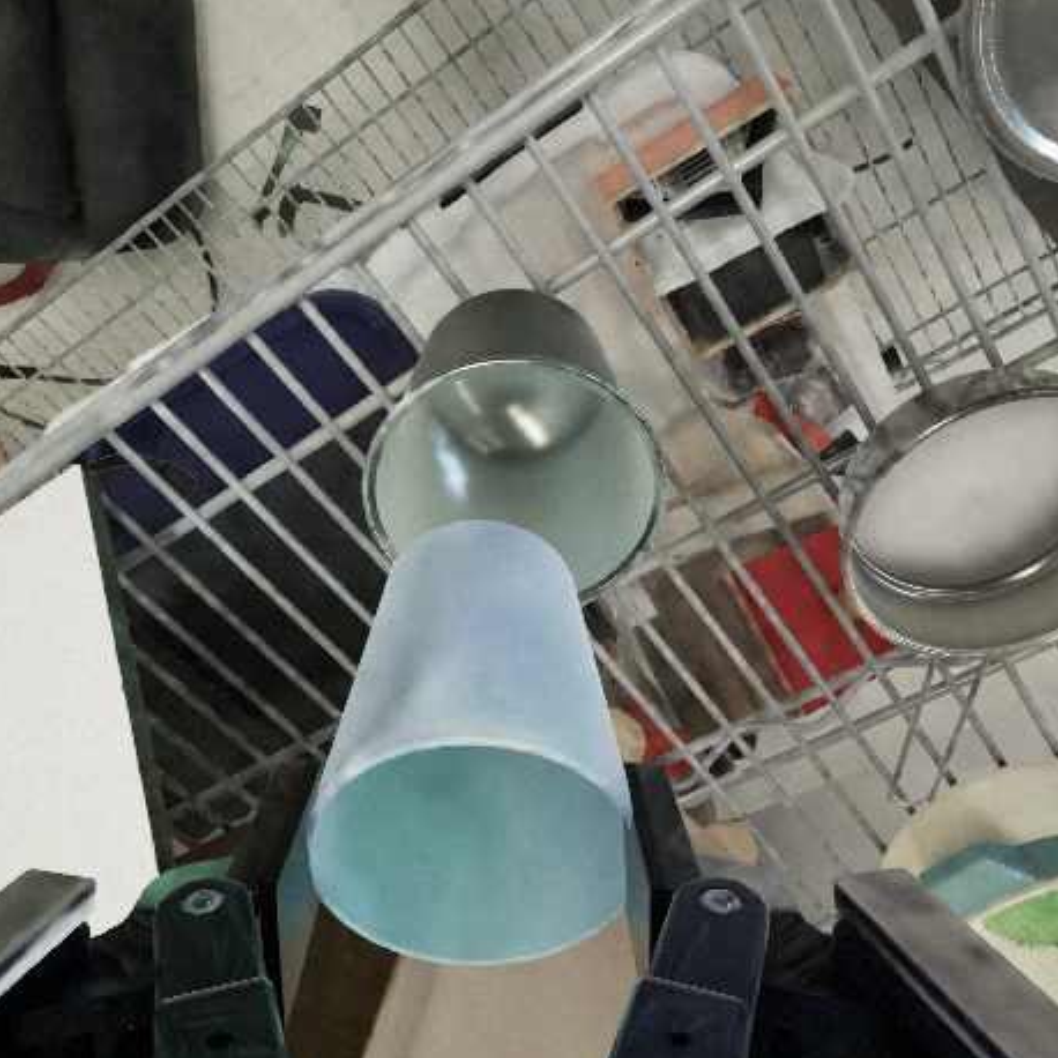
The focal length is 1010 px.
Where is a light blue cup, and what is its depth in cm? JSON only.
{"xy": [518, 765], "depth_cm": 19.9}
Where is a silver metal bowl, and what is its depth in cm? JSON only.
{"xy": [1019, 520], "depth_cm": 33.4}
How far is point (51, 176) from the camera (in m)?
0.855
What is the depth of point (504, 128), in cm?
26.5
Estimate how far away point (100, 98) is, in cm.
84.2
